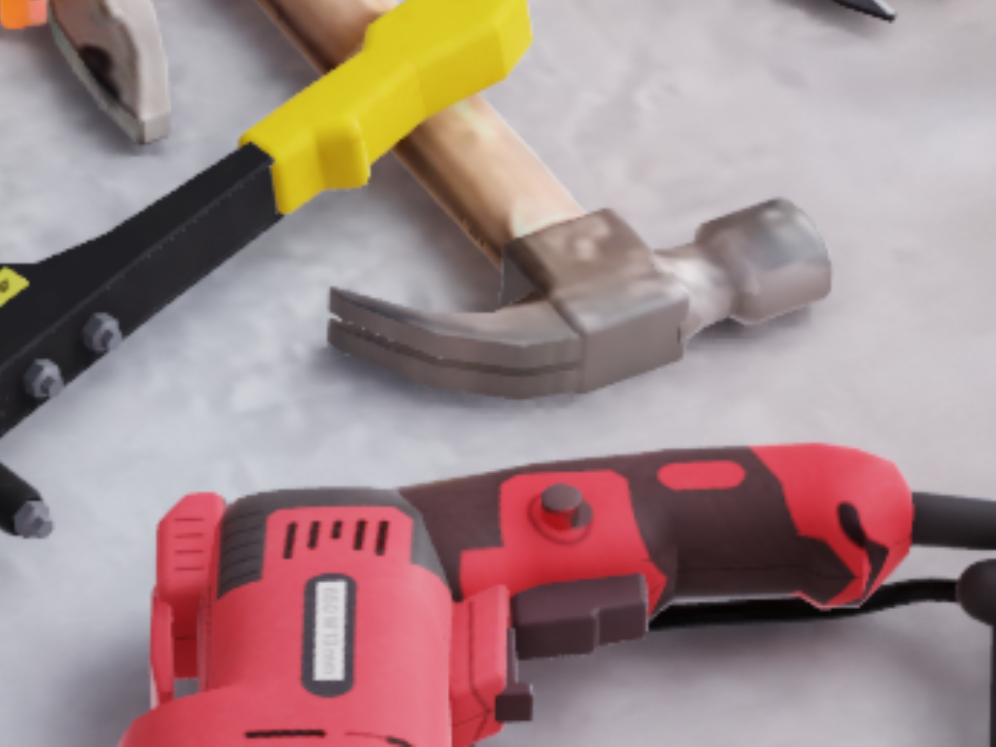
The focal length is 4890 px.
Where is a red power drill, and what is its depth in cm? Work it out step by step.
Location: (395, 609)
Opposite edges: (150, 636), (897, 566)
Apparent span = √((897 - 150)² + (636 - 566)²) = 750 px
Physical span ≈ 20.0 cm
Depth = focal length · physical span / apparent span = 4890 · 20.0 / 750 = 130.4 cm
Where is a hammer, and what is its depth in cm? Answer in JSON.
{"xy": [592, 328], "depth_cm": 137.8}
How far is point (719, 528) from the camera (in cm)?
129.0
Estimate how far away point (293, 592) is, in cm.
124.4
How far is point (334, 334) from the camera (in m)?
1.402
